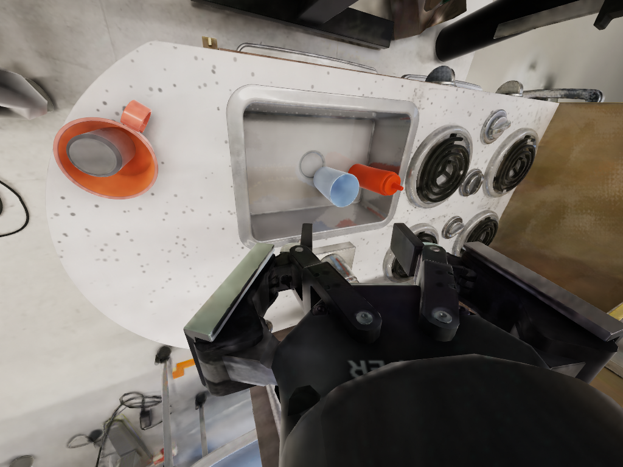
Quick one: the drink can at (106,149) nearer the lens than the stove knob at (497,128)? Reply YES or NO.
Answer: YES
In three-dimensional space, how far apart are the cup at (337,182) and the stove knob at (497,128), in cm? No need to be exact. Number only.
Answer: 27
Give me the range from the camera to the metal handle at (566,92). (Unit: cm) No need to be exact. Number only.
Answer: 44
